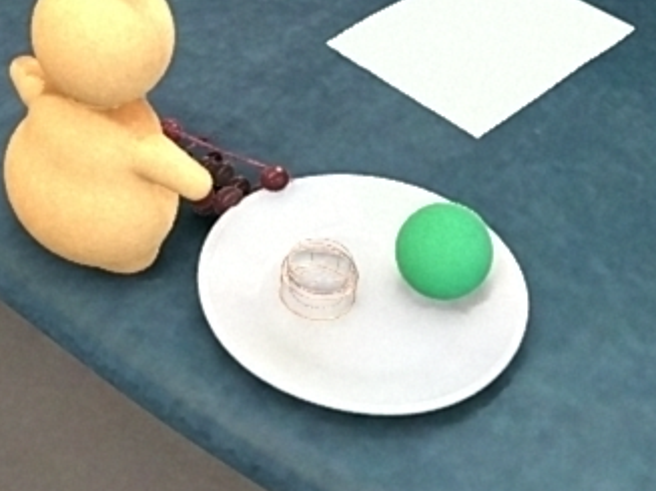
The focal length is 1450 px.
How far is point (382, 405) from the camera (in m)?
0.815
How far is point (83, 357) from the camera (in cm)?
88.6
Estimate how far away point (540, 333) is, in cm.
89.5
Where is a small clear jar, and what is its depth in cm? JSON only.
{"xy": [332, 307], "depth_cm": 88.2}
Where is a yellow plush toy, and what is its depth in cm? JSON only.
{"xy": [85, 167], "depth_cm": 85.9}
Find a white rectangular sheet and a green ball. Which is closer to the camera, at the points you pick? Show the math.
White rectangular sheet: pixel (540, 23), depth ≈ 117.2 cm
Green ball: pixel (440, 267), depth ≈ 87.3 cm
Depths: 87.3 < 117.2
Closer to the camera: green ball
